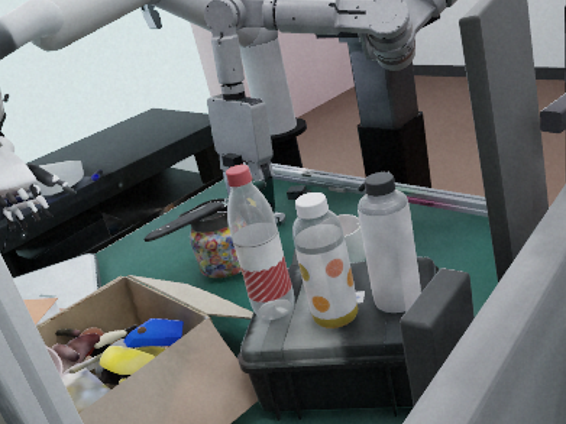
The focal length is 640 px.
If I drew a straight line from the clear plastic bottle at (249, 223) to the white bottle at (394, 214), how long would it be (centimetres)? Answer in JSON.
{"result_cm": 18.6}
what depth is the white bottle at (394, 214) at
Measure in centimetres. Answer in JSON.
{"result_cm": 78.3}
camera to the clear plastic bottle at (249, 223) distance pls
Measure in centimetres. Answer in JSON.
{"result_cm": 83.2}
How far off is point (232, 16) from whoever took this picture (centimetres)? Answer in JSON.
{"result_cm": 127.0}
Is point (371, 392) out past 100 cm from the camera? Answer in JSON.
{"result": false}
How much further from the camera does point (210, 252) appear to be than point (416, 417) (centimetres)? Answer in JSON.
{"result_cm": 95.7}
